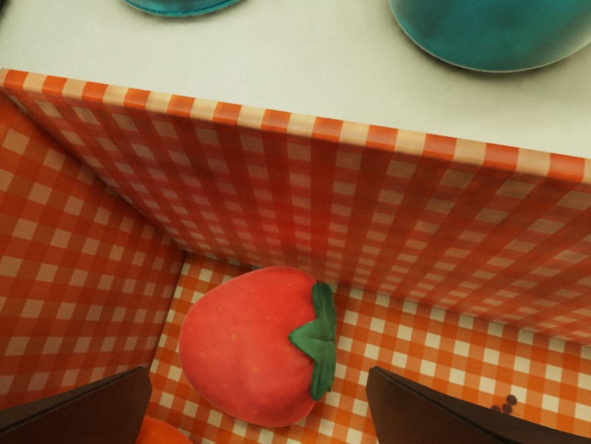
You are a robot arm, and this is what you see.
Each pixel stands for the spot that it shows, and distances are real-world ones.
### Let me check the distance from pixel (567, 31) to pixel (282, 366).
6.6 inches

### Can you tell if pixel (282, 366) is closer to the camera than pixel (341, 65)? Yes or no?
yes

### Looking at this photo, what's the depth of pixel (383, 350)?
5.7 inches

